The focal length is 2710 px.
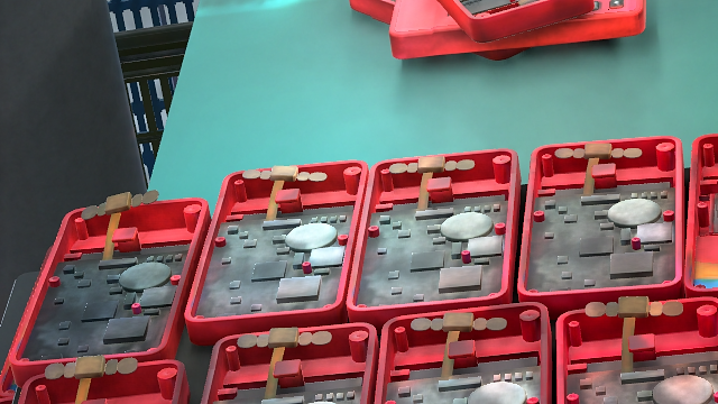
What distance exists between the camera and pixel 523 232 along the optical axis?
3.475 ft

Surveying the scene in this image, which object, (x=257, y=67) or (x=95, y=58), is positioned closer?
(x=257, y=67)

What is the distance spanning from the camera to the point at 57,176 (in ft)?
5.741

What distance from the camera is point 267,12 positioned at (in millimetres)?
1425

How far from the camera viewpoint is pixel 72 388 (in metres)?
1.018

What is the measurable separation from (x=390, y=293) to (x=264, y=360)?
58 mm

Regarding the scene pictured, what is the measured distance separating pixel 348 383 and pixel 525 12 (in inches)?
13.19

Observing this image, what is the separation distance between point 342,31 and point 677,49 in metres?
0.181

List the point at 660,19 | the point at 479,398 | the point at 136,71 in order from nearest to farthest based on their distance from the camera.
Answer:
the point at 479,398 < the point at 660,19 < the point at 136,71

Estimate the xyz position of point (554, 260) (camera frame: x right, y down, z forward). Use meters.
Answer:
(0.076, 0.023, 1.047)

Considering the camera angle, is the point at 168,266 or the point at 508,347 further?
the point at 168,266

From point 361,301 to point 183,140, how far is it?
0.283 metres

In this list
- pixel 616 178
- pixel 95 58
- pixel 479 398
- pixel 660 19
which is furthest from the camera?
pixel 95 58

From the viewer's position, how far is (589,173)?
1.102 metres

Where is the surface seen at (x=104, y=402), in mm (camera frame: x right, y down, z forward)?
(-93, 73, 989)

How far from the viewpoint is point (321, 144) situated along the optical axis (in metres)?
1.277

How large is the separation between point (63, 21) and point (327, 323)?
0.727 metres

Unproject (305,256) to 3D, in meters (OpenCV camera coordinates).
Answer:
(-0.021, 0.022, 1.080)

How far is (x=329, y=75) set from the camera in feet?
4.409

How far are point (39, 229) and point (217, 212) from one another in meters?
0.661

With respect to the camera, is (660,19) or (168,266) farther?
(660,19)

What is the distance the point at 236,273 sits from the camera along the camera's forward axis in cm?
107.6

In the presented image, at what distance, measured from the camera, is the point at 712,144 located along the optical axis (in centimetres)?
110.8
